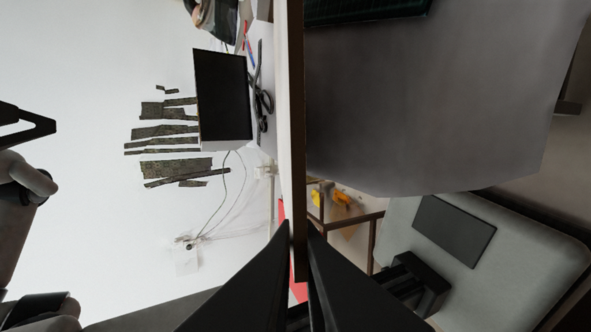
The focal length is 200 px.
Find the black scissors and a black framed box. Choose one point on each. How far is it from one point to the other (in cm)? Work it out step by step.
Black scissors: at (261, 97), depth ≈ 49.9 cm
Black framed box: at (216, 78), depth ≈ 59.5 cm
Gap across the image ≈ 17.3 cm
Depth gap = 59.5 - 49.9 = 9.6 cm
Distance = √(gap across the image² + depth gap²) = √(17.3² + 9.6²) = 19.8 cm
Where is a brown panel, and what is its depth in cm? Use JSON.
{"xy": [288, 16], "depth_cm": 7.2}
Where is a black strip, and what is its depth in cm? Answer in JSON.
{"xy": [260, 52], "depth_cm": 49.4}
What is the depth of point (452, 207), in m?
0.611
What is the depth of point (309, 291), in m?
0.089
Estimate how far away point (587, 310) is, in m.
0.368
